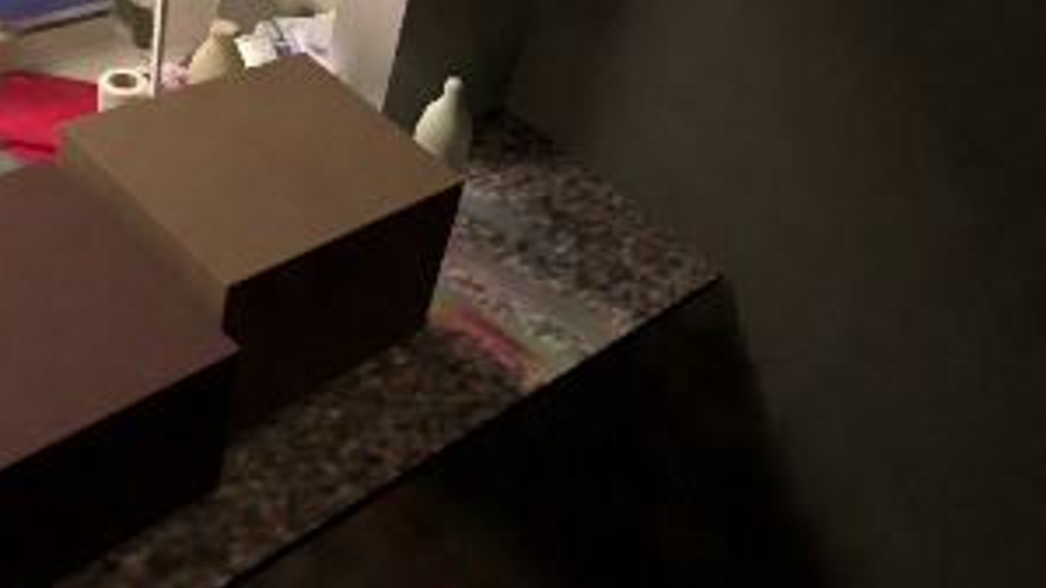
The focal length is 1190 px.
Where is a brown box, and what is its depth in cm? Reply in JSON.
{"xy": [278, 222], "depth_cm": 135.8}
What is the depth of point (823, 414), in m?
1.930
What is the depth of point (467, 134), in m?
1.781
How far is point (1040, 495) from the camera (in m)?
1.723
